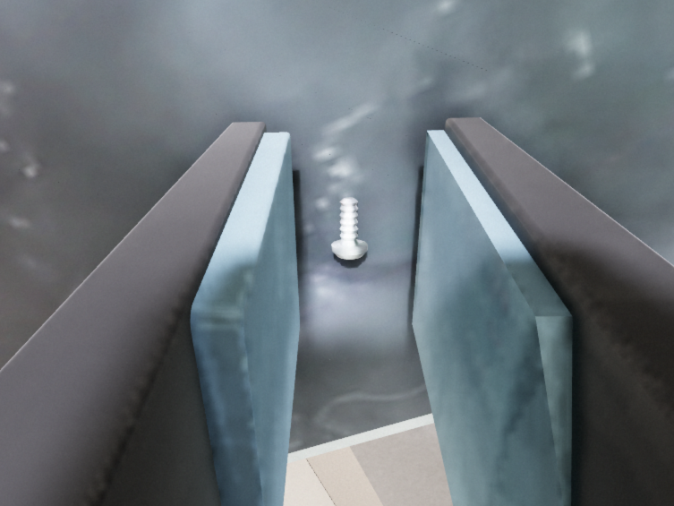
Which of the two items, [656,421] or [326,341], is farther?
[326,341]

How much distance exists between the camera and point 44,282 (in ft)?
0.267

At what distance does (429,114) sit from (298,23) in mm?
20

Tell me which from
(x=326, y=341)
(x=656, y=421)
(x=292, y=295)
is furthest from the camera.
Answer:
(x=326, y=341)

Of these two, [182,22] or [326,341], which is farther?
[326,341]

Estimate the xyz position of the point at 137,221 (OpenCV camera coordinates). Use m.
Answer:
(-0.030, -0.005, 0.076)

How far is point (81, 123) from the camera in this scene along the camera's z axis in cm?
7.0

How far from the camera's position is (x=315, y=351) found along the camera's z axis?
8.8 cm

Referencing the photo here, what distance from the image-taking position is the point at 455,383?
0.049 m

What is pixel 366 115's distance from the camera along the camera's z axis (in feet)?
0.227

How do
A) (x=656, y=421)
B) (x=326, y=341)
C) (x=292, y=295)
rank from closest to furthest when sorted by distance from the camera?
(x=656, y=421)
(x=292, y=295)
(x=326, y=341)

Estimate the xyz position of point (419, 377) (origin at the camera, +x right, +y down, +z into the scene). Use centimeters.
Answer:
(1.4, 2.1, 9.1)

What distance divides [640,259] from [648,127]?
47 millimetres

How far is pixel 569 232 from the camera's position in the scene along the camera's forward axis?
35 mm

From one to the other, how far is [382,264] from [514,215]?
41 millimetres

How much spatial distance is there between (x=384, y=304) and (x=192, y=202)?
0.048 m

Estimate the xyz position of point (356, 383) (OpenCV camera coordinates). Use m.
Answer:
(0.003, 0.023, 0.091)

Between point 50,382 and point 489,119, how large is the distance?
0.203 ft

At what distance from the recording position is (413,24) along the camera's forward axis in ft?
0.211

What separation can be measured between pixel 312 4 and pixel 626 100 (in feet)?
0.136

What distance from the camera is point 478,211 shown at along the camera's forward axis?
0.137 feet

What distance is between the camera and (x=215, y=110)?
0.069 metres
